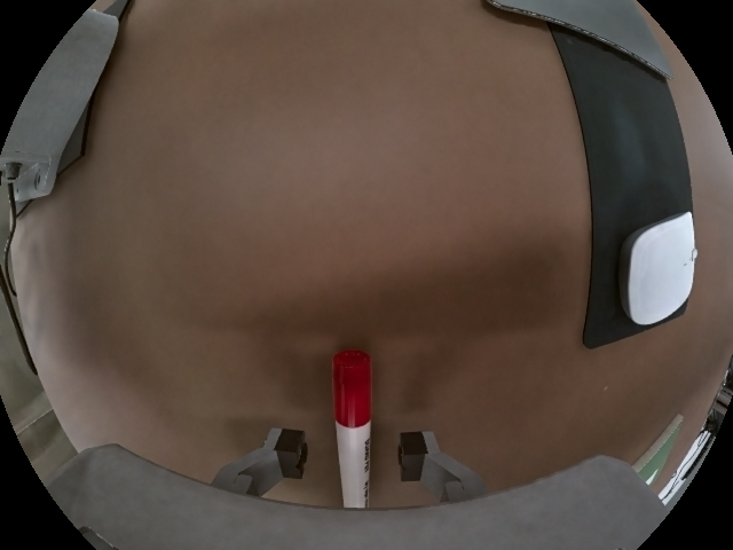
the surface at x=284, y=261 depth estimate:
105 mm
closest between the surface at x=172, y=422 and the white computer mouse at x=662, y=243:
the white computer mouse at x=662, y=243
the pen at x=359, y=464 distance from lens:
104 mm
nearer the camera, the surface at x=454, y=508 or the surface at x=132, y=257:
the surface at x=454, y=508
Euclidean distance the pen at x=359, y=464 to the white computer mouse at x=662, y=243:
197 mm
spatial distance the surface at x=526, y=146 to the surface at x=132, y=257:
206 mm
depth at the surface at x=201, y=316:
109 mm
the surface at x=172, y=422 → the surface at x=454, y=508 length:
169 mm
